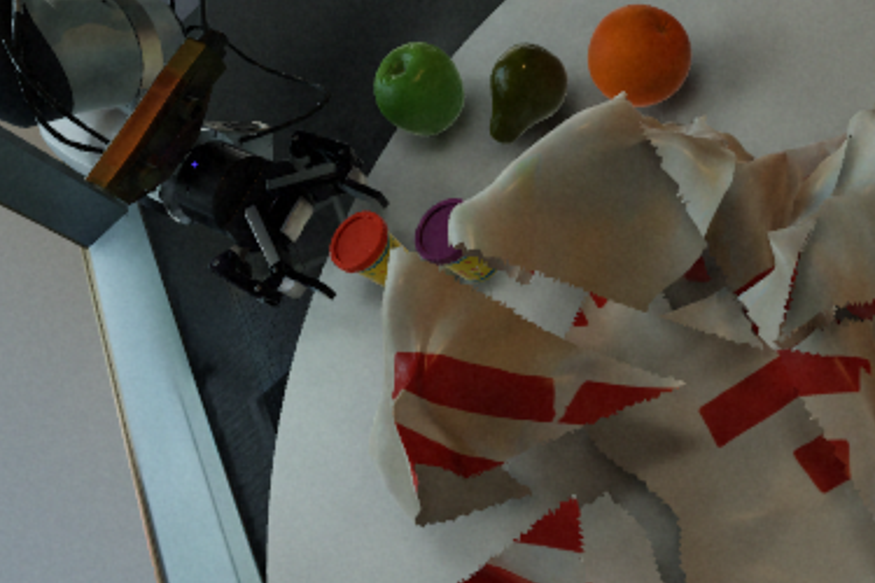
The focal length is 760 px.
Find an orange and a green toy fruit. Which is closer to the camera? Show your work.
Orange: pixel (628, 40), depth ≈ 54.5 cm
Green toy fruit: pixel (404, 82), depth ≈ 64.1 cm
Depths: 54.5 < 64.1
Closer to the camera: orange
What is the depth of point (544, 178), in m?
0.425
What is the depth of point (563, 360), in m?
0.432
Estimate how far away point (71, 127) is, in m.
0.671
